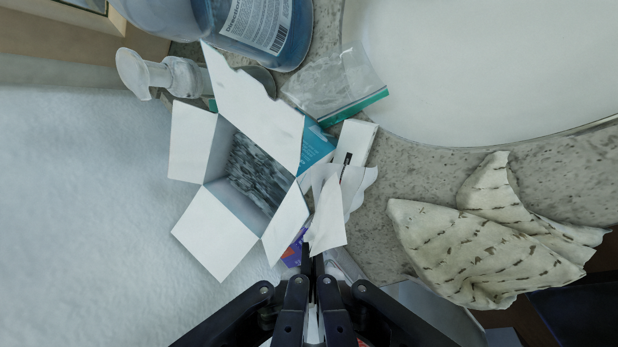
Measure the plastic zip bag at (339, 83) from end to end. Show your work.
Actual size ≈ 12.0 cm
Opposite edges: (298, 107), (371, 65)
Size in the image = √((371 - 298)² + (107 - 65)²) = 84 px
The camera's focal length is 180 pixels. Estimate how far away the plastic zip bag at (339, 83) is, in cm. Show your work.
Depth = focal length × actual size / size in the image = 180 × 12.0 / 84 = 25.7 cm
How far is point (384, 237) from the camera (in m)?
0.313
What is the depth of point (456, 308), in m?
1.076
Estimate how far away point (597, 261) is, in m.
0.818
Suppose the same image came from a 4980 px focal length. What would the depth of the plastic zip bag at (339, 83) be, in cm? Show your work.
Depth = focal length × actual size / size in the image = 4980 × 12.0 / 84 = 711.4 cm
